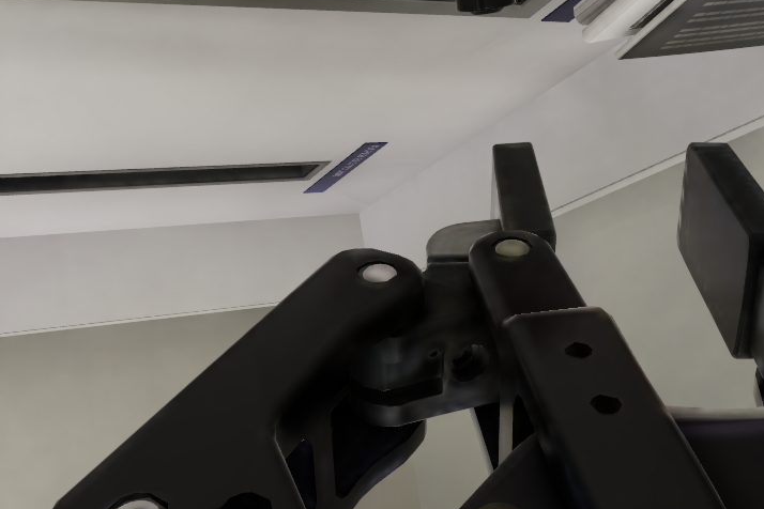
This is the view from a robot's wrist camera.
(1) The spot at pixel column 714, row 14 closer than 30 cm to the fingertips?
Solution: yes
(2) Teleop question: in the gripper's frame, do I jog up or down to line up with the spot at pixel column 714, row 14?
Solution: down
